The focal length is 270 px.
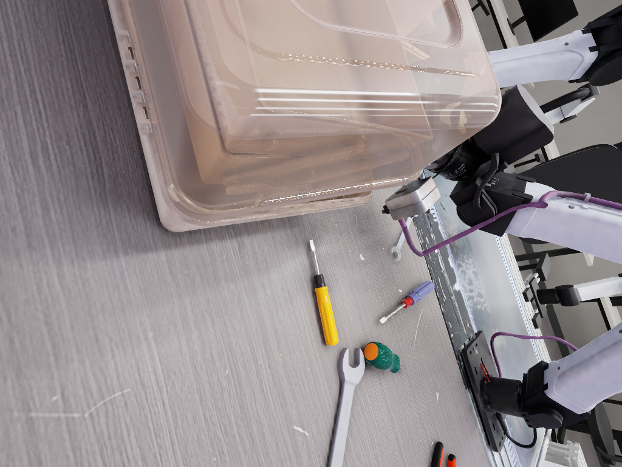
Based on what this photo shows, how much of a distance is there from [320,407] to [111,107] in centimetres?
39.0

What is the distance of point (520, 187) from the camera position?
339mm

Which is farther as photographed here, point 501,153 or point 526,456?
point 526,456

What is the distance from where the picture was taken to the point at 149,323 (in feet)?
0.783

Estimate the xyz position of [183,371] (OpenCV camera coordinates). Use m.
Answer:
(-0.115, 0.124, 0.246)

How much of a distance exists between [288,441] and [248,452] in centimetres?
4.7

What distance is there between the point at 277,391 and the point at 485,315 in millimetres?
615

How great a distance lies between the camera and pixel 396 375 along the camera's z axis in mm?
423

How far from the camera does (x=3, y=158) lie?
0.206 metres

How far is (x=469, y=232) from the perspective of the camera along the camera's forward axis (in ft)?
1.133

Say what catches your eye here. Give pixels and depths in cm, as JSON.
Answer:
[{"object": "short green screwdriver", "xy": [384, 359], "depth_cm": 36.5}, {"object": "large grey wrench", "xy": [346, 373], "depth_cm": 35.0}]

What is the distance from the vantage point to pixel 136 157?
265mm

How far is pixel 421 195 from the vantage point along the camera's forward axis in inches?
10.54

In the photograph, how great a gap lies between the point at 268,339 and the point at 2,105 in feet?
1.003

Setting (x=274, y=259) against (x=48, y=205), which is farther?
(x=274, y=259)

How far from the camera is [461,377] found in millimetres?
553

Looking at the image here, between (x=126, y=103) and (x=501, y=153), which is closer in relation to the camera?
(x=126, y=103)

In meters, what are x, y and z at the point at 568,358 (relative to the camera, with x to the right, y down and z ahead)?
(0.406, 0.197, 0.431)
